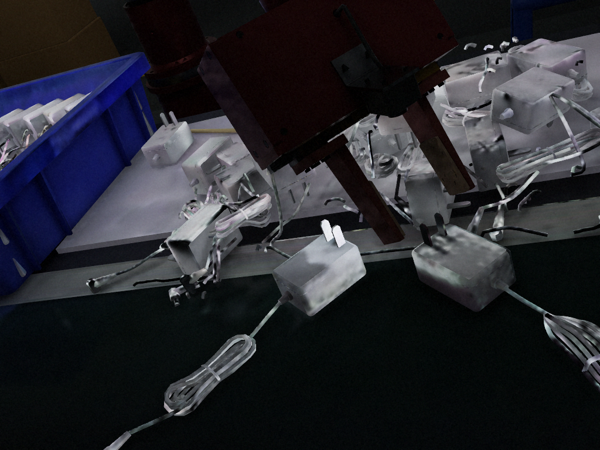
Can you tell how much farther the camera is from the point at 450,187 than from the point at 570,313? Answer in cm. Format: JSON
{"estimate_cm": 6.0}
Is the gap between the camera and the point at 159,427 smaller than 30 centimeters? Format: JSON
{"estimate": false}
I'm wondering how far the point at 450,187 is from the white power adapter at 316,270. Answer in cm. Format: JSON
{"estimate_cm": 10.3}
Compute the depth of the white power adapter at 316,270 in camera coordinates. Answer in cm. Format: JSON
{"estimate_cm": 42.9}
